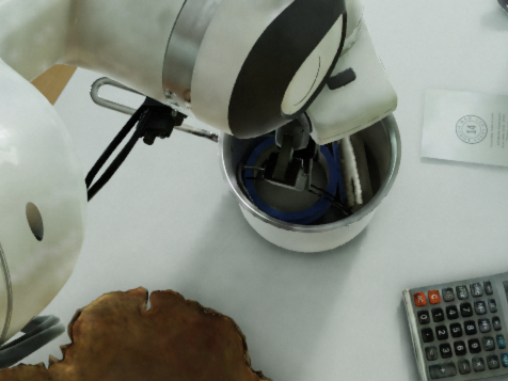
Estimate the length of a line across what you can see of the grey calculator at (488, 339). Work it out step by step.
Real size ≈ 9.9 cm
Edges: (477, 277), (495, 376)
Size in the image = √((495 − 477)² + (376 − 277)²) = 101 px
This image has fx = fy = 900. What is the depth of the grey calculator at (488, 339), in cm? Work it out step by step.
Distance = focal length × real size / size in the image = 900 × 9.9 / 101 = 88.2 cm
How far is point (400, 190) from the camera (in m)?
0.938
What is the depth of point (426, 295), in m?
0.889
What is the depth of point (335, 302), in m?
0.904
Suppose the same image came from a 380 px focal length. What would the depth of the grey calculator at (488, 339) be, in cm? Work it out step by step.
Distance = focal length × real size / size in the image = 380 × 9.9 / 101 = 37.2 cm
